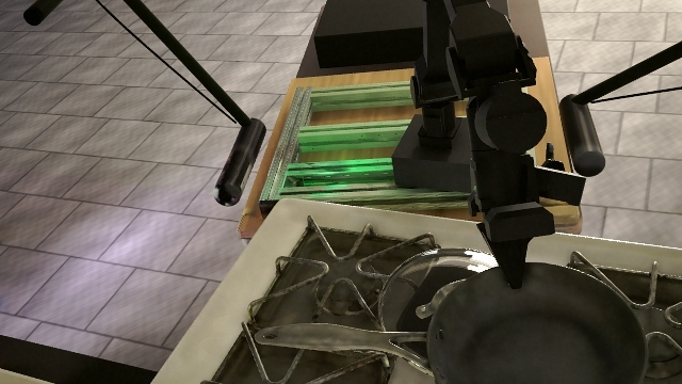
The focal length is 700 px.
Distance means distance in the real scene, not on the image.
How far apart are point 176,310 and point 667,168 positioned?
5.802 ft

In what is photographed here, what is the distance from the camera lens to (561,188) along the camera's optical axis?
0.736 meters

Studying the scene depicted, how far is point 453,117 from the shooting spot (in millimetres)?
1213

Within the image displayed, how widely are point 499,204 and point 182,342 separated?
0.473m

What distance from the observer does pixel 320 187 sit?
1310mm

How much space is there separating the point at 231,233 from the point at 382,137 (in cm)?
128.7

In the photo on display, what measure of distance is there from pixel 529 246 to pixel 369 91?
0.673m

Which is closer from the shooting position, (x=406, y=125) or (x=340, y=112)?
(x=406, y=125)

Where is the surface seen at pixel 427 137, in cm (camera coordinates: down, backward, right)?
(-9.6, -122.6, 15.1)

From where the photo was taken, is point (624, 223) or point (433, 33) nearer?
point (433, 33)

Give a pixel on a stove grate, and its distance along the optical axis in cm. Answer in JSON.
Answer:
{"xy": [298, 356], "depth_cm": 86.5}

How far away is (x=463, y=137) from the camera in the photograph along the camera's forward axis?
1.248m

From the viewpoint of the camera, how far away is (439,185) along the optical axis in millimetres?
1235

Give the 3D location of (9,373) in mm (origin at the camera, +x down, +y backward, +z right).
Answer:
(152, -589, -278)

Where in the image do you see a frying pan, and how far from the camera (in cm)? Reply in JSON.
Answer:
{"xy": [584, 330], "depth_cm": 73.9}

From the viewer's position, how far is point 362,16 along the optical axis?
1806 millimetres

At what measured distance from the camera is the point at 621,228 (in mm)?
2283

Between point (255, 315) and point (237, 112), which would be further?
point (237, 112)

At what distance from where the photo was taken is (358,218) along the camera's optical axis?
110.2 cm
